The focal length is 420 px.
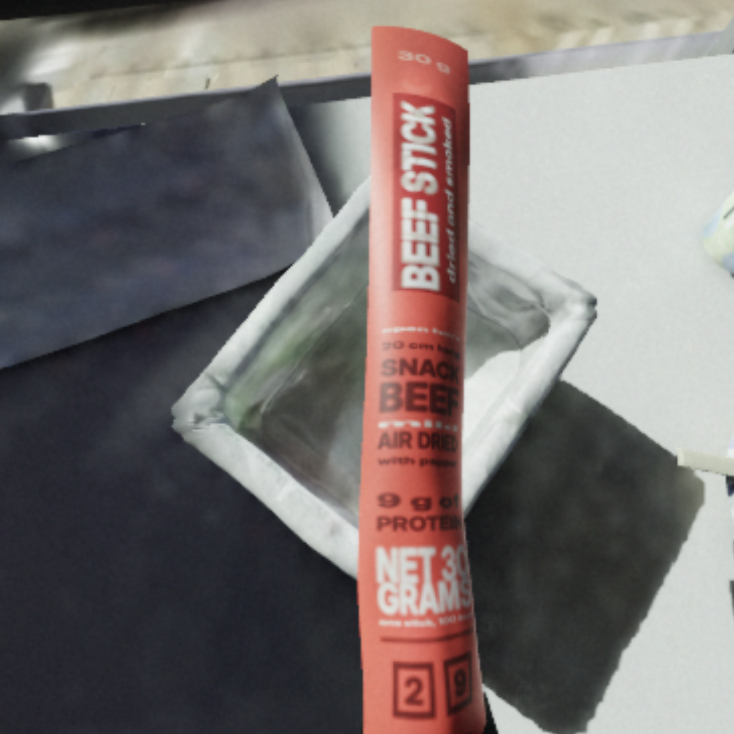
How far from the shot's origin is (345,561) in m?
0.18

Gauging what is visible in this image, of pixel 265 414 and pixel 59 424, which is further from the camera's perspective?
pixel 59 424

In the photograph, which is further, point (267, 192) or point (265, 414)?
point (267, 192)

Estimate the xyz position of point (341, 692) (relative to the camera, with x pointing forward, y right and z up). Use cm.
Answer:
(24.5, -1.0, -19.1)

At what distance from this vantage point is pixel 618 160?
334mm

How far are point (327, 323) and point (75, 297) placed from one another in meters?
0.20

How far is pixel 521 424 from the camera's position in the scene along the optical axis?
0.636 ft

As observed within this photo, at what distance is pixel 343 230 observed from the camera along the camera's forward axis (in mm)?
238

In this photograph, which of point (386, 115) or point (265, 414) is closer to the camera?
point (386, 115)

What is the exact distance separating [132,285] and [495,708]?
0.37 meters

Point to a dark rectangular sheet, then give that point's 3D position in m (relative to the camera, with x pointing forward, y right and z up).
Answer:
(257, 178), at (0.354, -0.081, 0.151)

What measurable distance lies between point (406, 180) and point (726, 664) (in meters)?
0.33

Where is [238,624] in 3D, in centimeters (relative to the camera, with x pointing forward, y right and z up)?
(26.3, -7.3, -15.7)

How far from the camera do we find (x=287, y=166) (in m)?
0.34

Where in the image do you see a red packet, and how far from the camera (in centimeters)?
[424,698], 7.9 centimeters

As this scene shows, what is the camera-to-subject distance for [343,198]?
1.143 ft

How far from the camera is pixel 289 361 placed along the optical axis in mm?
268

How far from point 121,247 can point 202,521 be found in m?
0.22

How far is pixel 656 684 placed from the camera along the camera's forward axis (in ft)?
0.74
